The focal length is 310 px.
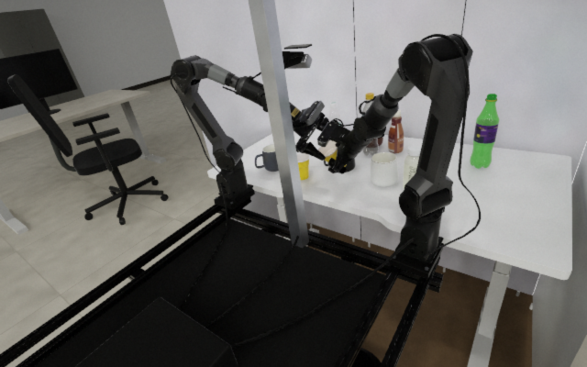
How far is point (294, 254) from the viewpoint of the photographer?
81.3 centimetres

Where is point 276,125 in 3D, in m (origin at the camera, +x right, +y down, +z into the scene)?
(-0.036, -0.125, 0.672)

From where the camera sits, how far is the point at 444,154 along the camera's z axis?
1.886 ft

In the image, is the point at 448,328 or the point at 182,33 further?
the point at 448,328

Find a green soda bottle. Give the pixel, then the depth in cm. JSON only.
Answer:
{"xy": [490, 112], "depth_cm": 96.1}

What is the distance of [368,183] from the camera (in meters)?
1.07

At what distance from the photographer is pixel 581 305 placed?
0.76 metres

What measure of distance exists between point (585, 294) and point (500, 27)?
80.5 centimetres

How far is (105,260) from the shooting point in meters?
2.03

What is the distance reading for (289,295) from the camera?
2.296 ft

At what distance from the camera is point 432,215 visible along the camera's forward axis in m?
0.66

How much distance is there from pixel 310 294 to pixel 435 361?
0.85 meters

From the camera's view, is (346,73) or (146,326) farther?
(346,73)

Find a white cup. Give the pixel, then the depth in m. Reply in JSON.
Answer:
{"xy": [385, 164], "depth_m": 0.995}

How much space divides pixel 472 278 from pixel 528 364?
41.9 centimetres

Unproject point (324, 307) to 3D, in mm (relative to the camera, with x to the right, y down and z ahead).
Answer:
(65, 263, 660)

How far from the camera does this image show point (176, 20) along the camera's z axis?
1174 millimetres

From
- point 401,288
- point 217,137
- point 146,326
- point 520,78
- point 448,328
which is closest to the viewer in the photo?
point 146,326

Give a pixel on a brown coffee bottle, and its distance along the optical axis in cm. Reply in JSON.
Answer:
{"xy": [395, 145], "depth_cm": 121.4}

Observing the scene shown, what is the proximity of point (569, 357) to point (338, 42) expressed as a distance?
1277 millimetres
